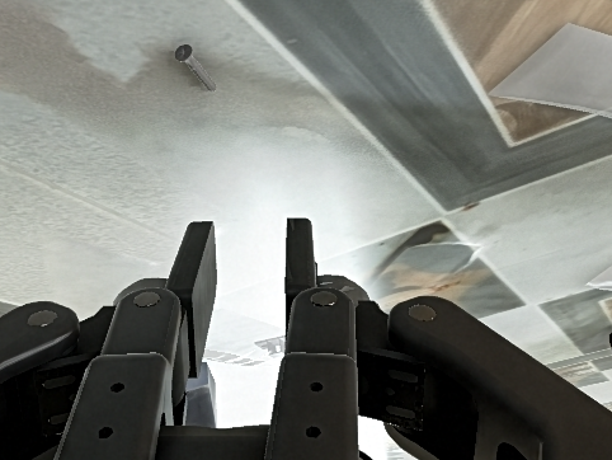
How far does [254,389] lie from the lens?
0.721 m

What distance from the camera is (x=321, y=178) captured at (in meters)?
0.304

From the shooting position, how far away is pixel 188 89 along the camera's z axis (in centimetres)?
22.7

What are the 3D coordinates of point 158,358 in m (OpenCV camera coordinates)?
(-0.024, 0.020, 0.103)

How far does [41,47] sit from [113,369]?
138 millimetres

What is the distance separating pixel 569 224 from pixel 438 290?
0.120 m

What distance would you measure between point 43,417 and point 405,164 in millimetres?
219

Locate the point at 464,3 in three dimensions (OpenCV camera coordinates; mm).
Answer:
(54, -78, 206)

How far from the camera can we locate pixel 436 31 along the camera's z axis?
21.7cm

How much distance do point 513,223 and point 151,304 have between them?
1.028 ft

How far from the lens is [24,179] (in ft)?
0.873

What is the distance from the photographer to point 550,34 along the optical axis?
0.229m

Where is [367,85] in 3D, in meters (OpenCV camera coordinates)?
(0.024, -0.057, 0.241)

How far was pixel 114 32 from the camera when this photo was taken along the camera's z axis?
19.4 centimetres

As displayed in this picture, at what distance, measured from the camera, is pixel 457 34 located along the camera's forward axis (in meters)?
0.221

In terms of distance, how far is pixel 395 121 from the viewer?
0.267 meters
